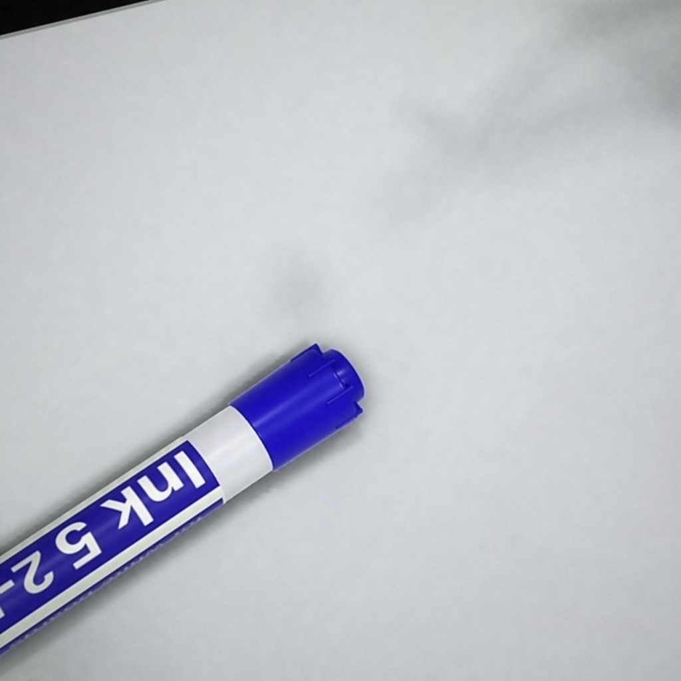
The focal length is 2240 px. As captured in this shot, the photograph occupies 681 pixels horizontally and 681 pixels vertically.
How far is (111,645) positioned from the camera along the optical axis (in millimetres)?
492

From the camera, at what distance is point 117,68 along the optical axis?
527 mm

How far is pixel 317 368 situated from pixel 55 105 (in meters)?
0.091

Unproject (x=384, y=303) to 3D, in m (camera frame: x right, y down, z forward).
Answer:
(0.010, -0.009, 0.521)

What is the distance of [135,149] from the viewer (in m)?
0.522

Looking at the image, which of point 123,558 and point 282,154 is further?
point 282,154

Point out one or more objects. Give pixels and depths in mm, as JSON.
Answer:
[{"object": "blue marker", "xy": [98, 556], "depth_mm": 479}]

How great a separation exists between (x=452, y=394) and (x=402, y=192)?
0.050 m

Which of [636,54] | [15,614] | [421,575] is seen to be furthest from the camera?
[636,54]

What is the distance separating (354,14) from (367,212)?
5.0cm

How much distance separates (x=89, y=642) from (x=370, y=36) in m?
0.159

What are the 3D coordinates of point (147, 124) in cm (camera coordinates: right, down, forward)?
(-4.5, -5.1, 52.4)

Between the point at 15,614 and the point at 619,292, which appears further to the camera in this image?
the point at 619,292

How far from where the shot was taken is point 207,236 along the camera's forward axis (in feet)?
1.703

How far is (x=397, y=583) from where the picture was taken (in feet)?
1.654

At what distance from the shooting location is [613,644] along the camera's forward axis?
50.7cm

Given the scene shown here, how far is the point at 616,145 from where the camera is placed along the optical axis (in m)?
0.539

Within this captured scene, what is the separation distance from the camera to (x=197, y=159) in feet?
1.718
